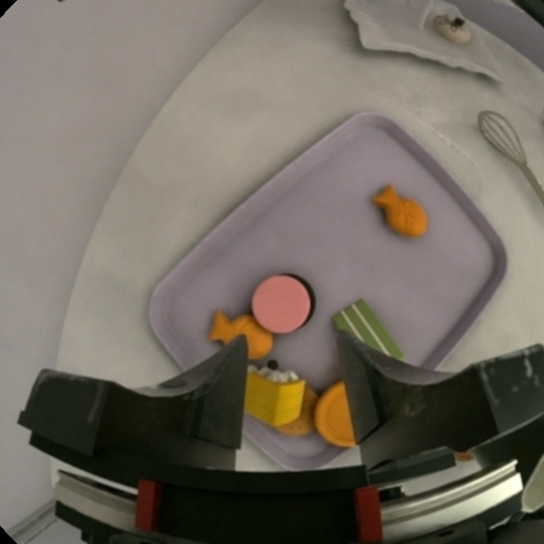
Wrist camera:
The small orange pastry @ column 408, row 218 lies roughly 14.5 cm from the fingertips.
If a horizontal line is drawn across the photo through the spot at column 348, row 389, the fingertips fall above it.
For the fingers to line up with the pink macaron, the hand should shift 1.0 cm left.
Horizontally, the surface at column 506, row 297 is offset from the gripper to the right.
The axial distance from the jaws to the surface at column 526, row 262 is 7.6 cm.
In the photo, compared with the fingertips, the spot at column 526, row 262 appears higher.
